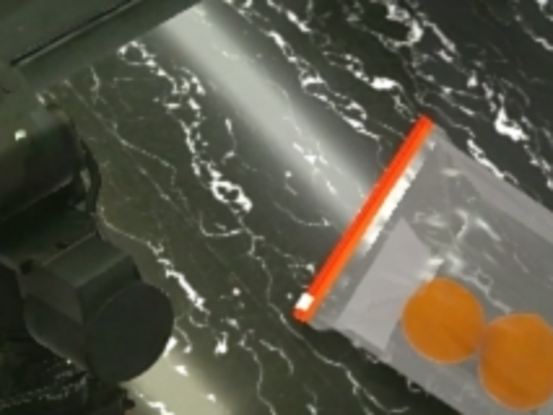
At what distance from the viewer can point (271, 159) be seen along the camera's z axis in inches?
51.94

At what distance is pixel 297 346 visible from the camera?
1.235m

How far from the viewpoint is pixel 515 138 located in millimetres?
1415

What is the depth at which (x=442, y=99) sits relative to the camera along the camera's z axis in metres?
1.412

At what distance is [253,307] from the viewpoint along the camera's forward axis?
124.1 cm

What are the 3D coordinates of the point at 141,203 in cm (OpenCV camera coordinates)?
(-12.0, -0.4, 125.9)

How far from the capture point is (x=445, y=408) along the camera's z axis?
124.7cm

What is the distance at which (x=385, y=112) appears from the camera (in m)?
1.383

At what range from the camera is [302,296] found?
3.973 ft

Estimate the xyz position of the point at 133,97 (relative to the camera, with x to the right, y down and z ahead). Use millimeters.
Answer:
(-133, -104, 1309)

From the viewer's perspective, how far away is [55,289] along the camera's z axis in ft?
2.400
